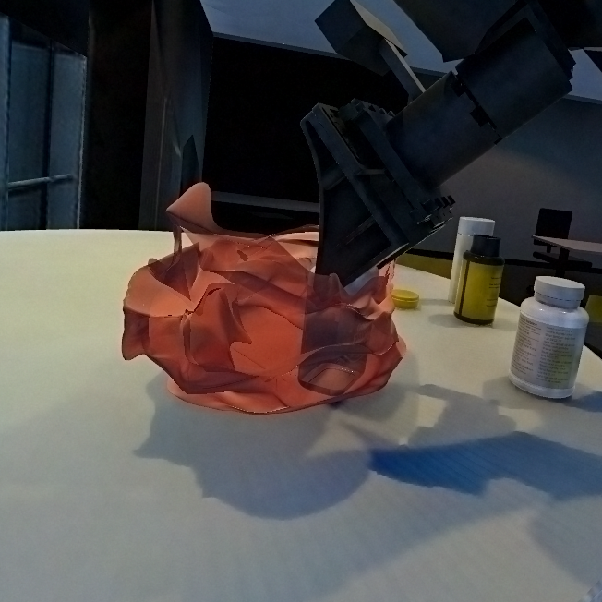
distance camera the orange plastic bag seen at (231, 306)
No need to be exact. Answer: About 11 inches
Would the point at (428, 167) be farther from the viewpoint than the bottle seen at (468, 303)? Answer: Nope
How much more distant from the viewpoint is the point at (102, 347) than the point at (421, 506)? No need to be exact. Answer: About 7 inches
between the point at (366, 258) and the point at (408, 382) which is further from camera Answer: The point at (408, 382)
Would you say the point at (559, 513) sits under 20 inches away from the camera? Answer: Yep
i need the depth for the point at (428, 473)
No need to be exact. Answer: About 12 inches
If you measured straight from the orange plastic bag seen at (231, 306) to the bottle seen at (468, 303) with a ruler, what would you get? No need to be exact. Answer: About 15 inches
Quick check: how far is the point at (559, 513) from the point at (428, 473)? No need to be exact. Answer: About 3 inches
